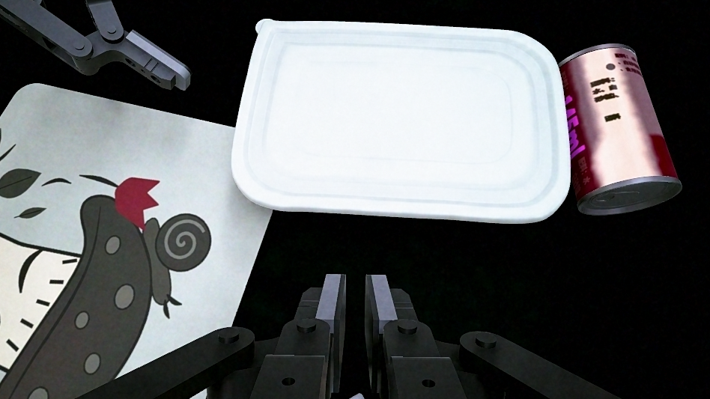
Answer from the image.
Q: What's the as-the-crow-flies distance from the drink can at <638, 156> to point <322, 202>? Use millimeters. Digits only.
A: 167
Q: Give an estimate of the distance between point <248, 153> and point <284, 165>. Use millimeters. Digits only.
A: 23
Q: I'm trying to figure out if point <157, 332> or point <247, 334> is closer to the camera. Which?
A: point <247, 334>
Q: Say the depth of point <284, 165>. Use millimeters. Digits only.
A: 247
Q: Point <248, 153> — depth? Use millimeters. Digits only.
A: 252
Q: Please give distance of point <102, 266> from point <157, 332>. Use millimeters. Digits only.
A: 55
